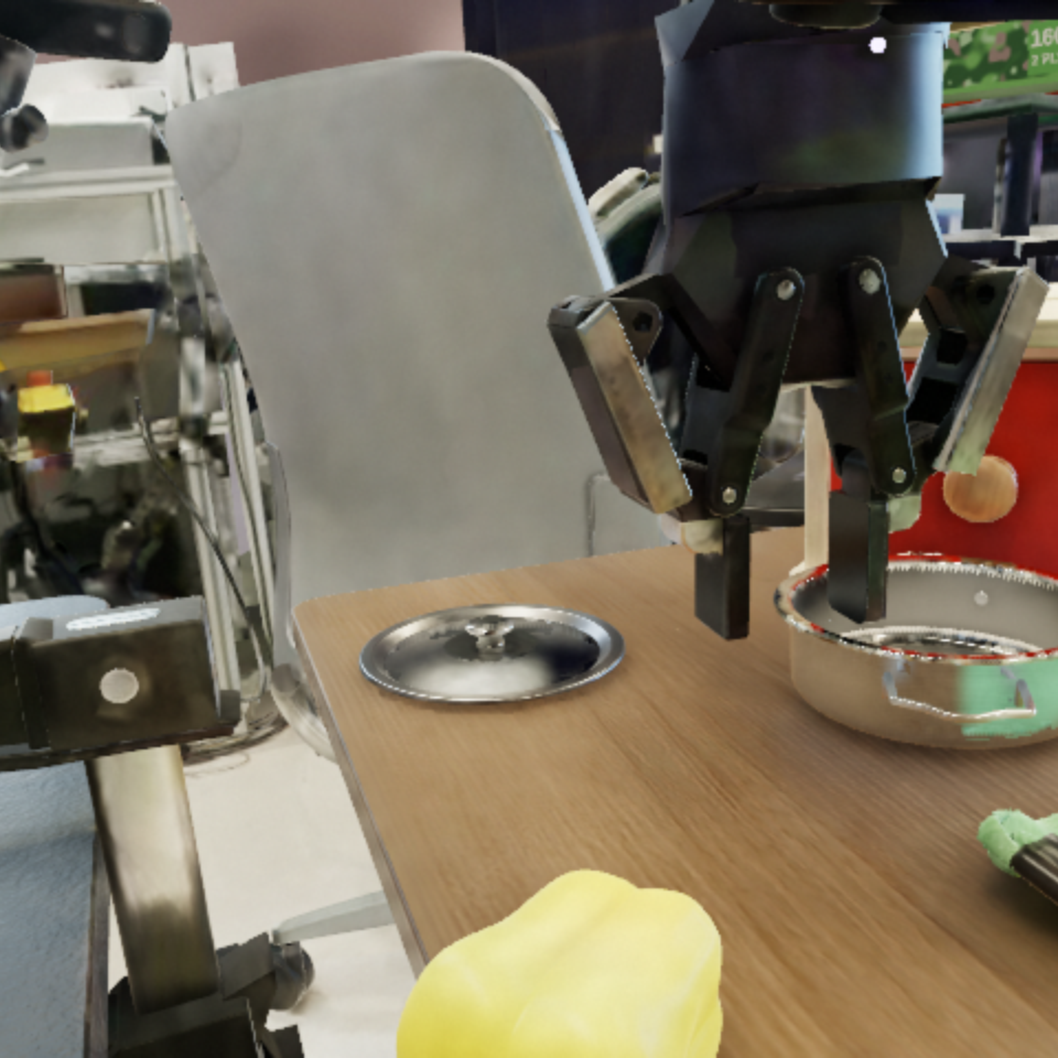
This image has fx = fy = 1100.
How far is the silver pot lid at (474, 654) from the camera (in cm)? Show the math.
Real span ~ 9.8 cm
Opposite edges: (359, 654), (625, 654)
Span in the image = 625 - 359 = 266 px
Distance from the camera = focal length * real span / span in the image = 1100 * 9.8 / 266 = 40.5 cm
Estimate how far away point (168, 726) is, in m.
0.219
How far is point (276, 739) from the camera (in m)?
2.003
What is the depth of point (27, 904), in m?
0.202
